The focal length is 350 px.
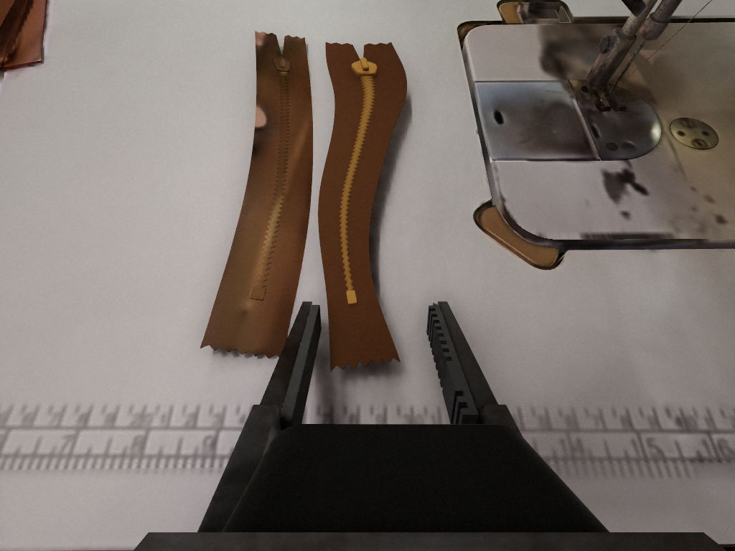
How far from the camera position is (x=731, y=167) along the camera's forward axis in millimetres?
183

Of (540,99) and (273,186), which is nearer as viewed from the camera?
(273,186)

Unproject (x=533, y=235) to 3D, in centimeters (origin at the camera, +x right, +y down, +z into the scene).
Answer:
(7.8, -1.9, 16.5)

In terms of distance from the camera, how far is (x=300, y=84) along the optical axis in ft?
0.69

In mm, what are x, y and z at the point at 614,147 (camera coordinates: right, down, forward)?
(132, -69, 189)

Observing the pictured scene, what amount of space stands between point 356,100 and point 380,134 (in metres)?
0.03

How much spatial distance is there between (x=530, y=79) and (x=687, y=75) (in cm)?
9.7

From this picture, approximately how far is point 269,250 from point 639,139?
0.20 m

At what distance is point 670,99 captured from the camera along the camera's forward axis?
207mm

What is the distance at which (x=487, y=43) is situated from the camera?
0.23m

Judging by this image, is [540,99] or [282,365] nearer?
[282,365]

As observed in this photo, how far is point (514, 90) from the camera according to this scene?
21.1cm

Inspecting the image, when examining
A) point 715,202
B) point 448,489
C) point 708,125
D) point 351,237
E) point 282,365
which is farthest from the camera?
point 708,125

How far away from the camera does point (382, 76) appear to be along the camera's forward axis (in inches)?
7.86

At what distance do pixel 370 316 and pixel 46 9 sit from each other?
1.072 feet

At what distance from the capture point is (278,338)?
14.1 centimetres

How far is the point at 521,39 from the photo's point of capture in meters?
0.23
